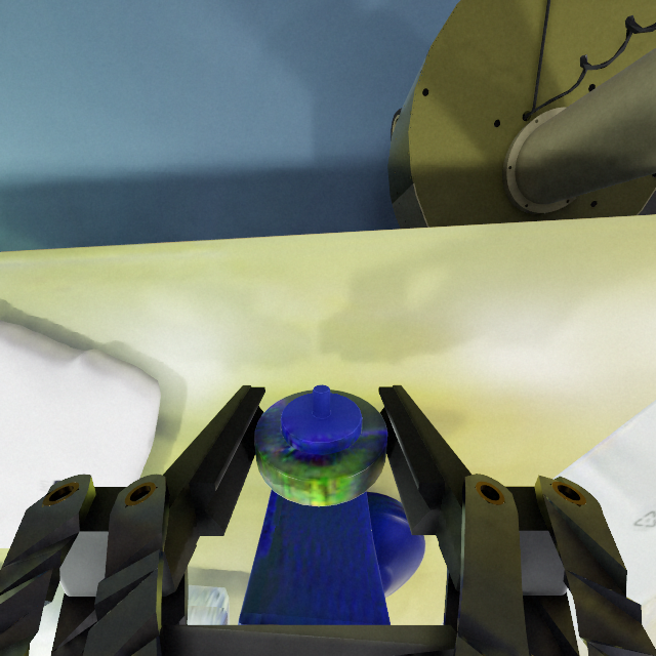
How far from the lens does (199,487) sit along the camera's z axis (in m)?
0.064

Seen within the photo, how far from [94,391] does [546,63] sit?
2.792 ft

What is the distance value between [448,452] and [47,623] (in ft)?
1.178

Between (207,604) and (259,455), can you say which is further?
(207,604)

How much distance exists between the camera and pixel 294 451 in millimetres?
87

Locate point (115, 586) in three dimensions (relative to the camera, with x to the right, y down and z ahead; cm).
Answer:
(-3.8, 4.6, 3.9)

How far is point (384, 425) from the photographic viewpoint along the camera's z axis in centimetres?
10.2

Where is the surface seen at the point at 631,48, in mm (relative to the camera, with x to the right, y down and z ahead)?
(584, -537, 424)

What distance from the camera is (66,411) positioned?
0.144 meters

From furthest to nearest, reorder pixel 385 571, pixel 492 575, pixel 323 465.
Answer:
pixel 385 571 → pixel 323 465 → pixel 492 575

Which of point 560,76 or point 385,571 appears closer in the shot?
point 385,571

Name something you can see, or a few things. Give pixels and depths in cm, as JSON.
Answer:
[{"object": "tape roll", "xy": [298, 448], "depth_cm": 8.8}]

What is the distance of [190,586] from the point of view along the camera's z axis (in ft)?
0.711

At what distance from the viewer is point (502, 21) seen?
1.352ft

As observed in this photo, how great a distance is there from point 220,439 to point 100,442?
0.450 feet

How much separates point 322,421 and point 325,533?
8.2 cm

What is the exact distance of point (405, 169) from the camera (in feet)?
1.640

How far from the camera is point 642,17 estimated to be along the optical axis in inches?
16.24
